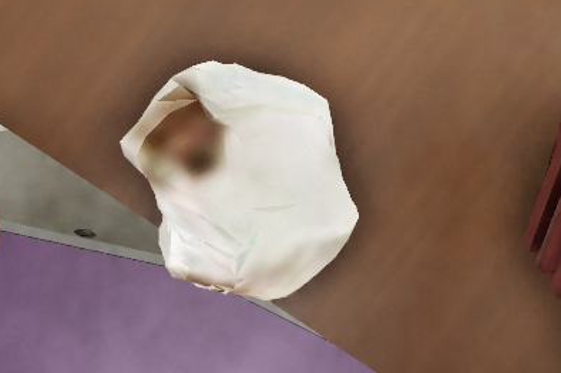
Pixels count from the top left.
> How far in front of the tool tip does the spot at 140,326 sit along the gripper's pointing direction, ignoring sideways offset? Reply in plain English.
Only counting the approach direction, the spot at 140,326 is forward of the fingertip plane by 65 mm.
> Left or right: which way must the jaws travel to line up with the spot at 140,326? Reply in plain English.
In this image, the spot at 140,326 sits on the gripper's left.
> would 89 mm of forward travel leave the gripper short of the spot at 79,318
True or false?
false
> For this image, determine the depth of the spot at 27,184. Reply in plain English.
Seen from the camera, the spot at 27,184 lies at a depth of 244 mm.
